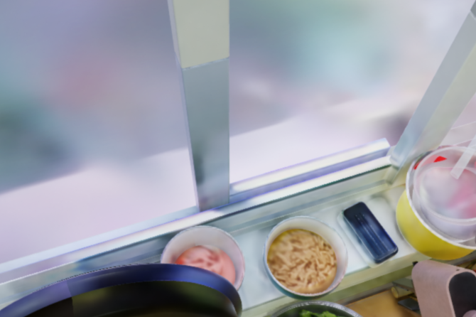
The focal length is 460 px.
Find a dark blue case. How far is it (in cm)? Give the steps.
Pixel: (381, 249)
Endpoints: (348, 206), (386, 261)
Span in pixels = √((386 − 348)² + (261 − 206)²) = 67 px
Real span ≈ 10.7 cm
Distance = focal length × real span / span in pixels = 460 × 10.7 / 67 = 73.5 cm
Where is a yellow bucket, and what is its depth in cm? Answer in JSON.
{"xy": [467, 181], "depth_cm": 70.6}
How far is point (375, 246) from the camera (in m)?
0.756
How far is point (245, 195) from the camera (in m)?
0.787
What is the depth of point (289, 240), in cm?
74.4
